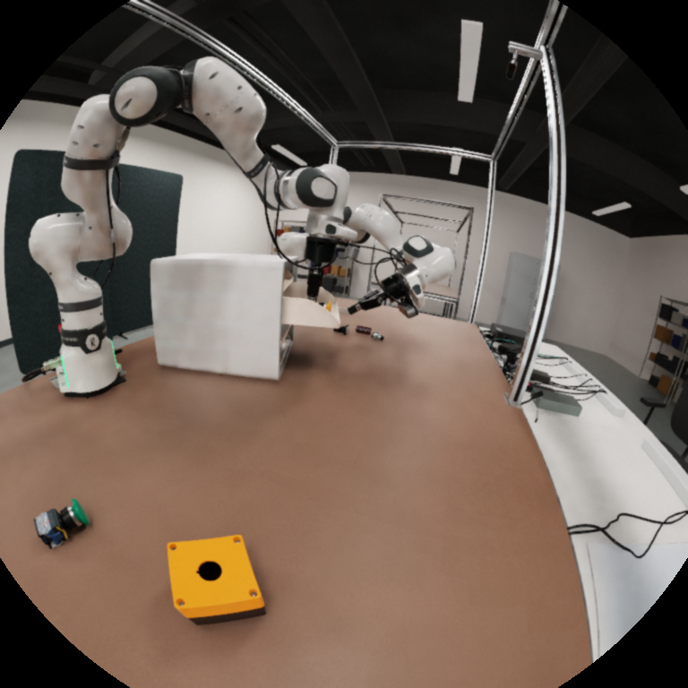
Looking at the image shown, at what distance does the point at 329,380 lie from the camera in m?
0.711

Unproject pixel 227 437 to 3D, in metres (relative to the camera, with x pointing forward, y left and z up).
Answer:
(0.446, 0.206, -0.166)

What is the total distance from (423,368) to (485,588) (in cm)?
68.8

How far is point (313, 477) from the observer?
39.3 centimetres

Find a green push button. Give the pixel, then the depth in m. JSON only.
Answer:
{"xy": [77, 512], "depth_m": 0.179}

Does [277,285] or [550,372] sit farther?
[550,372]

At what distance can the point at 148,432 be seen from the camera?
1.325 ft

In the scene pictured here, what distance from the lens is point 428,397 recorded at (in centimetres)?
67.6

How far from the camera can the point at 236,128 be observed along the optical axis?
1.161ft

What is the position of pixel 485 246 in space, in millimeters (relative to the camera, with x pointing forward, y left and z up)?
(1571, -919, 629)

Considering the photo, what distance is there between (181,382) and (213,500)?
0.371 metres

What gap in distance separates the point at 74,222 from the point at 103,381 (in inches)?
13.81

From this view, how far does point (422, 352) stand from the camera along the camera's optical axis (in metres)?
1.029

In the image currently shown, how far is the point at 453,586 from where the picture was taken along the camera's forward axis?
0.221 meters

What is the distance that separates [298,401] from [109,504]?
0.432m

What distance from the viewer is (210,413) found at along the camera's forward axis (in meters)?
0.504

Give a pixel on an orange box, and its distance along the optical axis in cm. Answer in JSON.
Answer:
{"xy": [208, 585], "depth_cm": 15.4}

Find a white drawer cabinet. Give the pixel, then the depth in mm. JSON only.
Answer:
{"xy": [246, 313], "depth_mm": 604}

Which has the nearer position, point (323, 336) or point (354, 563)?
point (354, 563)

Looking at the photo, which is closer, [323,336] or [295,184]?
[295,184]
